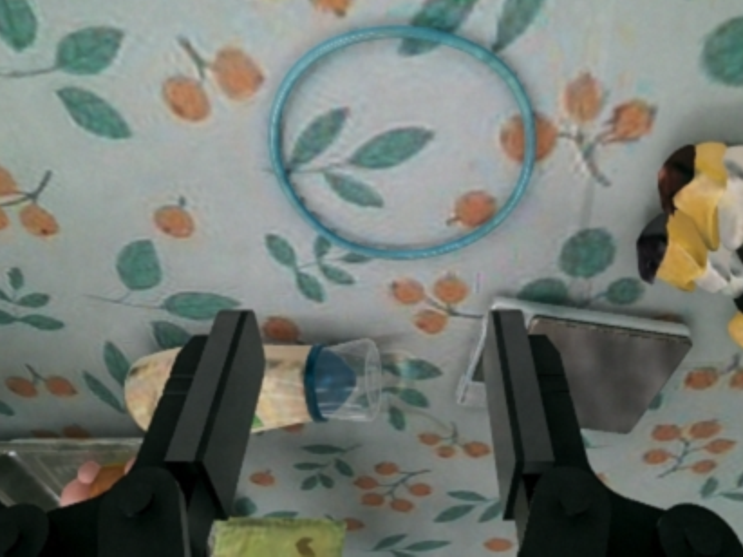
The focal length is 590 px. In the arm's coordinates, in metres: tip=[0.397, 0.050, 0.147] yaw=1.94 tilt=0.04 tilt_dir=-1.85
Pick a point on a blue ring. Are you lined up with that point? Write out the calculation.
Blue ring: at (275, 158)
Spot straight below the gripper: (402, 57)
Gap right in the image ≈ -0.063 m
Gap up in the image ≈ -0.050 m
Image right, in the arm's axes = (cos(yaw), sin(yaw)) = (cos(1.94), sin(1.94)) = (-0.361, 0.933)
Image up, in the arm's axes = (-sin(yaw), cos(yaw)) = (-0.933, -0.361)
Move = gap right * image right + gap up * image up = -0.063 * (-0.361, 0.933) + (-0.050) * (-0.933, -0.361) = (0.069, -0.041) m
Target = tip + move = (0.397, 0.050) + (0.069, -0.041) = (0.466, 0.009) m
Length of the move = sqrt(0.069^2 + (-0.041)^2) = 0.080 m
Lined up (within 0.02 m)? 0.080 >= 0.02, so no
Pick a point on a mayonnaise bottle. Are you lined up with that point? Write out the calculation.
Mayonnaise bottle: at (299, 398)
Spot straight below the gripper: (402, 57)
Gap right in the image ≈ -0.062 m
Gap up in the image ≈ -0.197 m
Image right, in the arm's axes = (cos(yaw), sin(yaw)) = (cos(1.94), sin(1.94)) = (-0.361, 0.933)
Image up, in the arm's axes = (-sin(yaw), cos(yaw)) = (-0.933, -0.361)
Move = gap right * image right + gap up * image up = -0.062 * (-0.361, 0.933) + (-0.197) * (-0.933, -0.361) = (0.206, 0.013) m
Target = tip + move = (0.397, 0.050) + (0.206, 0.013) = (0.603, 0.063) m
Length of the move = sqrt(0.206^2 + 0.013^2) = 0.206 m
Lined up (within 0.02 m)? 0.206 >= 0.02, so no
